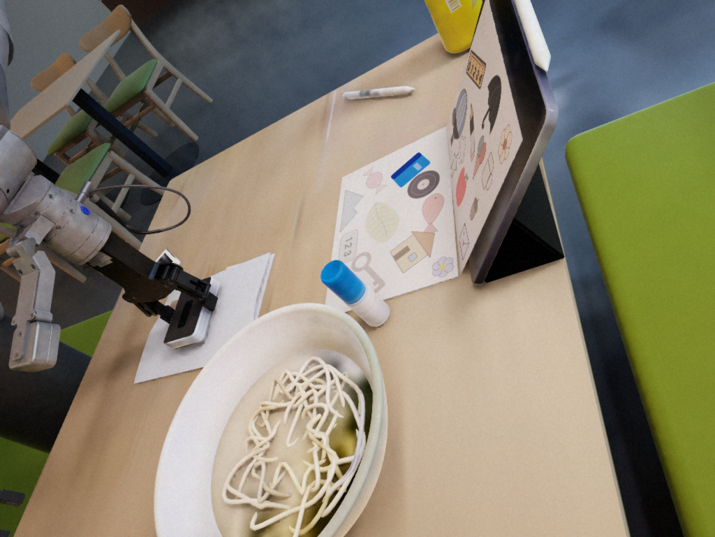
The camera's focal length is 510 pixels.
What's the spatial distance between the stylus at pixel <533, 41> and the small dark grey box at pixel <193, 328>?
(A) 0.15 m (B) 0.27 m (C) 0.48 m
C
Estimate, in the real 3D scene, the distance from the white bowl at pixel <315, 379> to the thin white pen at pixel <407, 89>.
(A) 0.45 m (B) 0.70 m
A
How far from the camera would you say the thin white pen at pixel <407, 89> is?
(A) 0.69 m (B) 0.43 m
A
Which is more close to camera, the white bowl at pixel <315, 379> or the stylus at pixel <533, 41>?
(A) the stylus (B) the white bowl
A
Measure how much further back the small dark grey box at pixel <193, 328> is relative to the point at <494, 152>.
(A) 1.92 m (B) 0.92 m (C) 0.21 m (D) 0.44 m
C
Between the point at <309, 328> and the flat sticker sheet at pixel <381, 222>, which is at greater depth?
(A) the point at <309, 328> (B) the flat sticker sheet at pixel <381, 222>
B
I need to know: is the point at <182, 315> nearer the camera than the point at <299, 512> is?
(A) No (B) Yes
A
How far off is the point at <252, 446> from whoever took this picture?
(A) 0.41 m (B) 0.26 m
A
